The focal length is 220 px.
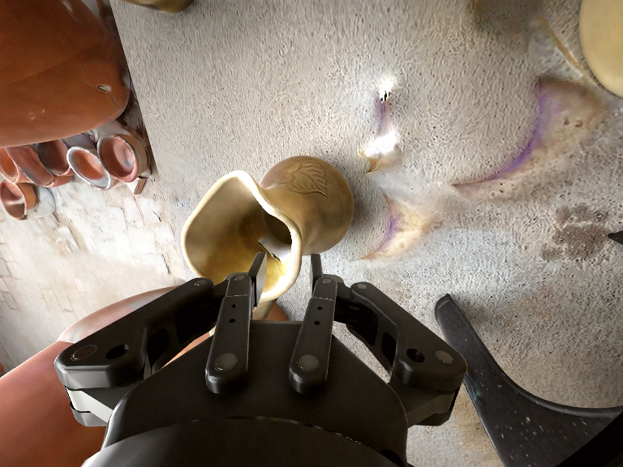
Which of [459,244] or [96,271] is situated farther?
[96,271]

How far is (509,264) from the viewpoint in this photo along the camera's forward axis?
36.8cm

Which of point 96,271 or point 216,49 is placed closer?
point 216,49

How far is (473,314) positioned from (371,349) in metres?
0.412

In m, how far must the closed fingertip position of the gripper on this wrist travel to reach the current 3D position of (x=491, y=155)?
0.359

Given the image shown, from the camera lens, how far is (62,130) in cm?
60.9

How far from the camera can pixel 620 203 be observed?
30.7 centimetres

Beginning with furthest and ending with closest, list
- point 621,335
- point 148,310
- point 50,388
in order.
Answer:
point 50,388
point 621,335
point 148,310

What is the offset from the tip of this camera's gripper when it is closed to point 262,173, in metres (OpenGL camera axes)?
(-0.082, 0.144, -0.279)

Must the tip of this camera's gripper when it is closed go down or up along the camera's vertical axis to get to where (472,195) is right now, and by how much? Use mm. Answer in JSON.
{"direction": "up", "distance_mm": 84}

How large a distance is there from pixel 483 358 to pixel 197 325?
1.170ft

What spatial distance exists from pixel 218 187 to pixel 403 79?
1.062 feet

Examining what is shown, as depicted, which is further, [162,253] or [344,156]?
[162,253]

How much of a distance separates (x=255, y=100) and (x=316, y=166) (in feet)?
0.680

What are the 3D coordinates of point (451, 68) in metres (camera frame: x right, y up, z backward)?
(0.200, 0.236, -0.317)

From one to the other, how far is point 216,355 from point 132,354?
29 mm

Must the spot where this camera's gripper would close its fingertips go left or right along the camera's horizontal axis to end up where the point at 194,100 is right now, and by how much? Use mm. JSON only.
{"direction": "left", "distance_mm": 218}

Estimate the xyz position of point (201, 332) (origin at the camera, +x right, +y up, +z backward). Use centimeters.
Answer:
(-5.6, -5.1, -11.4)

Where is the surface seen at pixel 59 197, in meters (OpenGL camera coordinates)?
(-1.150, 0.165, -1.014)

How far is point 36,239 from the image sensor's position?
1.172 m

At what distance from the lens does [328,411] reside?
62 millimetres

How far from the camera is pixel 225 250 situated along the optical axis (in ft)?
0.830

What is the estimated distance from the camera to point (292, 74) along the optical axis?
0.380 metres

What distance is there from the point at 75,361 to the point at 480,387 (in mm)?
381

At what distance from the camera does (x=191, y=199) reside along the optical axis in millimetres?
520

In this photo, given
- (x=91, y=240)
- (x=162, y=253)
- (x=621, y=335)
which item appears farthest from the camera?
(x=91, y=240)

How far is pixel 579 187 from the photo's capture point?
1.032ft
